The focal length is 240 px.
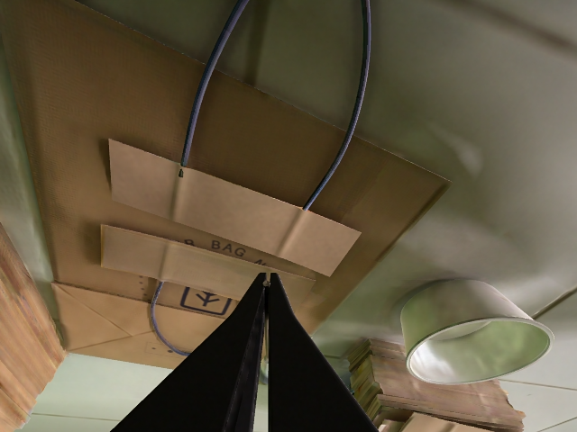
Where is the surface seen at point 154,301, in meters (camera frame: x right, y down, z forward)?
(-0.115, 0.074, 0.209)

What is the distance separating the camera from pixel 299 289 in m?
0.205

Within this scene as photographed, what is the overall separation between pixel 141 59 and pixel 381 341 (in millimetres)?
308

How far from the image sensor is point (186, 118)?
0.129 metres

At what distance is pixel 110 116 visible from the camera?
0.128m

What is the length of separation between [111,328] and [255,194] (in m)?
0.213

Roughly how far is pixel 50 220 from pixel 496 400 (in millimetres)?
434

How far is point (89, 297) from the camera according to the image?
207 millimetres

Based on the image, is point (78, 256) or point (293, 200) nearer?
point (293, 200)

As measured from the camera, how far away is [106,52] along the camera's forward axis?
11.2cm

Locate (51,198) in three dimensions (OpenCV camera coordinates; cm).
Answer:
(-15.1, -1.1, 15.5)

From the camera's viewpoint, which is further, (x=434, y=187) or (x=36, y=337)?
(x=36, y=337)

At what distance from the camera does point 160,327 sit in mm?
235

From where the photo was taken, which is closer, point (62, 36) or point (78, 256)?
point (62, 36)

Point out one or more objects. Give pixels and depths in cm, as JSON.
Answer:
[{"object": "brown cardboard strip", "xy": [127, 246], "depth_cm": 17.0}, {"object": "white bowl", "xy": [464, 333], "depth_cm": 24.2}]

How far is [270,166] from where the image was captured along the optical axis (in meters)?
0.145

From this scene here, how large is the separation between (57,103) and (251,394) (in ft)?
0.535

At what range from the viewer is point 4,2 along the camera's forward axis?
0.333 ft
